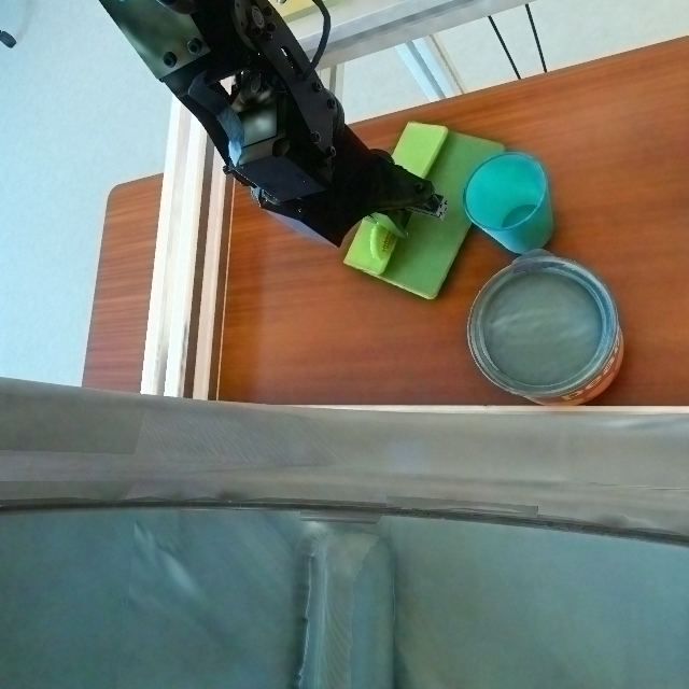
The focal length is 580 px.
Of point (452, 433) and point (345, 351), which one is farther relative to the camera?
point (345, 351)

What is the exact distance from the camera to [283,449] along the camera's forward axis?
0.780 ft

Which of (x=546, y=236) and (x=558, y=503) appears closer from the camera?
(x=558, y=503)

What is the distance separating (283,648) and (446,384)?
174 mm

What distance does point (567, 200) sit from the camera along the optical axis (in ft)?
1.058

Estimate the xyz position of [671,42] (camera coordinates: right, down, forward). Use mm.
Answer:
(176, -163, 312)

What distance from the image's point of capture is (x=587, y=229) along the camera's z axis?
0.314 metres

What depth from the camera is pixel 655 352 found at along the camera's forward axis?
0.287 meters

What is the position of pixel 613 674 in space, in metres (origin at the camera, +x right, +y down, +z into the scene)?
(0.081, 0.100, 0.175)

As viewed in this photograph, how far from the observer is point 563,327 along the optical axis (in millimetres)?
262

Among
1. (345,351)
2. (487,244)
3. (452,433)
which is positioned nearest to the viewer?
(452,433)

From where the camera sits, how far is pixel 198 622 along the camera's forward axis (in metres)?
0.202

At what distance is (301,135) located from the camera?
0.231m

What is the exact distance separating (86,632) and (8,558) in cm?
3.6

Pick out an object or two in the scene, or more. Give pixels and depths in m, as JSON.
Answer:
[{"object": "teal cup", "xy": [506, 181], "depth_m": 0.309}]

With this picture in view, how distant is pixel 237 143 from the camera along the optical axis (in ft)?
0.694

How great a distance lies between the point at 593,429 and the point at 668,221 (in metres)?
0.144
